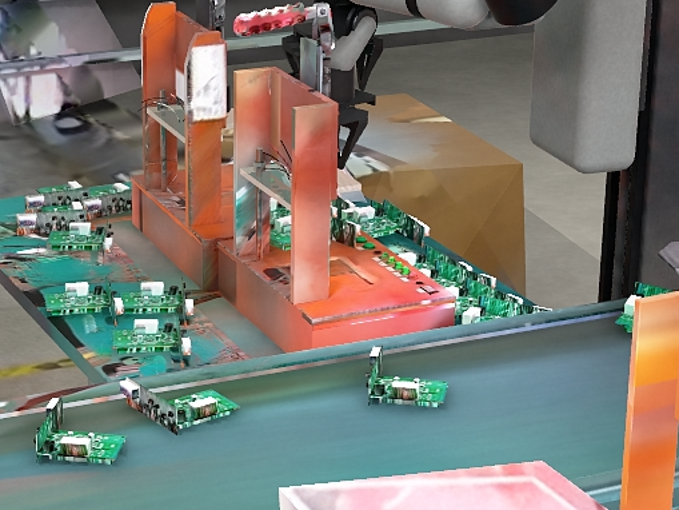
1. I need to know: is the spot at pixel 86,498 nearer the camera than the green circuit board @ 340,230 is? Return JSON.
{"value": true}
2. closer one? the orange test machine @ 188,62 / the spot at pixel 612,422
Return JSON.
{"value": "spot at pixel 612,422"}
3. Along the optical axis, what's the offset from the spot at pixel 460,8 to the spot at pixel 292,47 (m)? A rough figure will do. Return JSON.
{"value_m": 0.5}
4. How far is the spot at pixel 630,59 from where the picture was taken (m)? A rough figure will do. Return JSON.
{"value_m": 2.7}
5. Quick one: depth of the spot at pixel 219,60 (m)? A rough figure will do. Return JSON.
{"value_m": 2.6}
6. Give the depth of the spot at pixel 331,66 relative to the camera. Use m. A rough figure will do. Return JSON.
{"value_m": 2.6}
